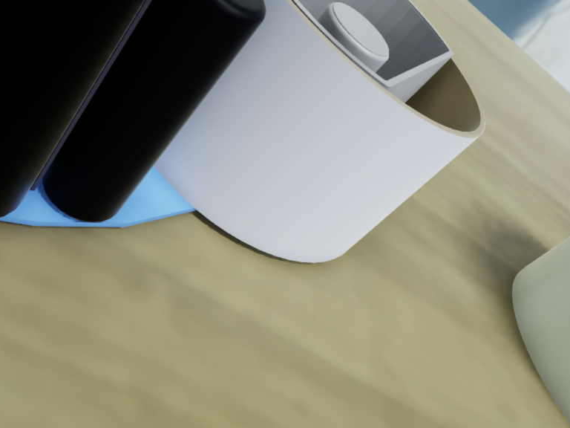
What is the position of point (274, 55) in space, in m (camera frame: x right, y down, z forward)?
(-0.002, -0.030, 0.117)

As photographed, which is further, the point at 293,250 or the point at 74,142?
the point at 293,250

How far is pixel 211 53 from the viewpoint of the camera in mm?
91

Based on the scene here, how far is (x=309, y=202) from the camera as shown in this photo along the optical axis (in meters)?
0.13

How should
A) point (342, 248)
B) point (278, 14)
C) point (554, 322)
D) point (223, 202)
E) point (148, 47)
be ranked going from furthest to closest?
point (554, 322), point (342, 248), point (223, 202), point (278, 14), point (148, 47)

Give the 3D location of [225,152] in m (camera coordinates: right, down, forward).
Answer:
(-0.012, -0.013, 0.129)

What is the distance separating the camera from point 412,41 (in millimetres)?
175

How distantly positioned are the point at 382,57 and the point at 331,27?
12mm

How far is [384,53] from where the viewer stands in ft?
0.40

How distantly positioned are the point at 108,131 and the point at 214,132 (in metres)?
0.03

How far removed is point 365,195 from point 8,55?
7.9cm

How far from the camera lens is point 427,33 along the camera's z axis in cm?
17.2

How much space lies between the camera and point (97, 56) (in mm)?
84

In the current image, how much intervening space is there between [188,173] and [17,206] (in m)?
0.04

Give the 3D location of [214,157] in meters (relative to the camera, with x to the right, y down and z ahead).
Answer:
(-0.015, -0.012, 0.130)

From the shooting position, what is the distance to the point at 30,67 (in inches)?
3.17

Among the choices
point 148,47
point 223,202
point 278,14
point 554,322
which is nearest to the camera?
point 148,47

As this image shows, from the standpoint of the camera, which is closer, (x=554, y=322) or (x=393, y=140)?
(x=393, y=140)

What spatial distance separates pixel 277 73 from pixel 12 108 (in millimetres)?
50

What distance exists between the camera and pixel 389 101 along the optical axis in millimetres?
117

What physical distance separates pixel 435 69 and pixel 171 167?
7.5cm

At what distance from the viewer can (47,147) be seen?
95 mm

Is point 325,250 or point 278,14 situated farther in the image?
point 325,250
